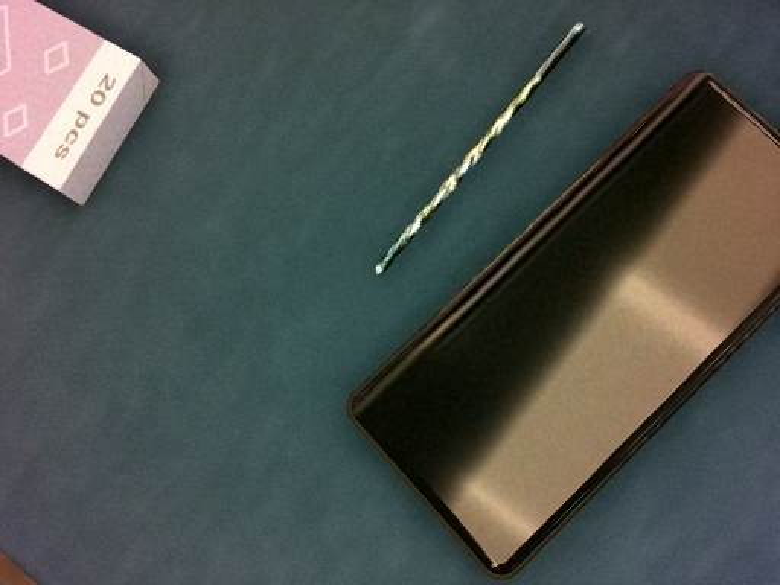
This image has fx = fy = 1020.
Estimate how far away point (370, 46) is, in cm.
36.1
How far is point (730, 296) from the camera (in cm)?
32.5
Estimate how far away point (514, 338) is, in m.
0.330
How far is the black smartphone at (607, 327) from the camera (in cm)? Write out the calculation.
Actual size ≈ 7.6 cm
Endpoints: (518, 233), (682, 406)
Size in pixels = sqrt((682 - 518)^2 + (406 - 233)^2) = 238 px
Depth = focal length * actual size / size in pixels = 1020 * 7.6 / 238 = 32.6 cm
